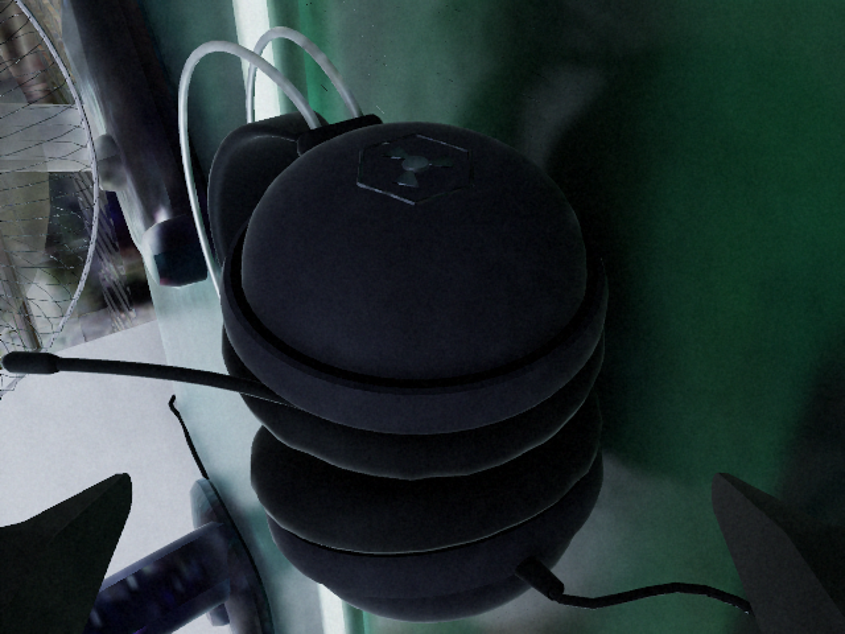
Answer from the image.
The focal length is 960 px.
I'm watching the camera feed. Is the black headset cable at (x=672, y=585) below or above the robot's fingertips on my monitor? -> The black headset cable at (x=672, y=585) appears below the robot's fingertips in the picture.
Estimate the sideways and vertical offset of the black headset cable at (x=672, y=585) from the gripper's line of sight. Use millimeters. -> 64mm right and 59mm down to line up with the black headset cable at (x=672, y=585).
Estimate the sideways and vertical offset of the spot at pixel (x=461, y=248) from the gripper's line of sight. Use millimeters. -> 9mm right and 30mm up to line up with the spot at pixel (x=461, y=248).
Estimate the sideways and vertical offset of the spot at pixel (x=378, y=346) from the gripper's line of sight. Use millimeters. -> 10mm left and 10mm up to line up with the spot at pixel (x=378, y=346).
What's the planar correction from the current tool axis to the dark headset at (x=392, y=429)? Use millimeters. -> Aligning the claw with the dark headset at (x=392, y=429) in the gripper's own frame takes 7mm left and 11mm down.
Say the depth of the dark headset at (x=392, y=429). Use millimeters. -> It's 222mm away.
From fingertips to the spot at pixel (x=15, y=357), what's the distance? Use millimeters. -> Roughly 135mm.
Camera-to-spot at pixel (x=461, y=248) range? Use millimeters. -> The camera is 217mm from the spot at pixel (x=461, y=248).
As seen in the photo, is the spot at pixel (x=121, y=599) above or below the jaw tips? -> The spot at pixel (x=121, y=599) appears below the jaw tips in the photo.
